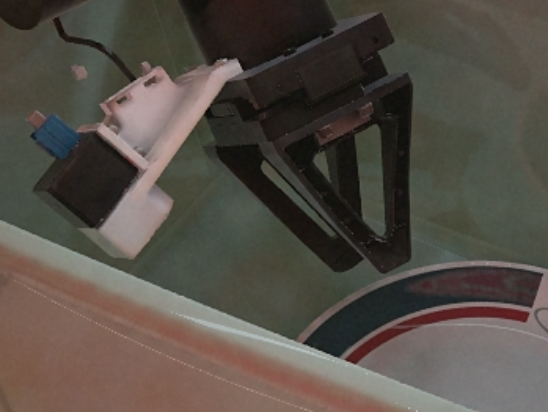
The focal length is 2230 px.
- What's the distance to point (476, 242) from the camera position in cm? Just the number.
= 102.8
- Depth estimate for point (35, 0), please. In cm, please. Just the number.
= 86.0
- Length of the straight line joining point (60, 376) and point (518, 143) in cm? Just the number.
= 22.7
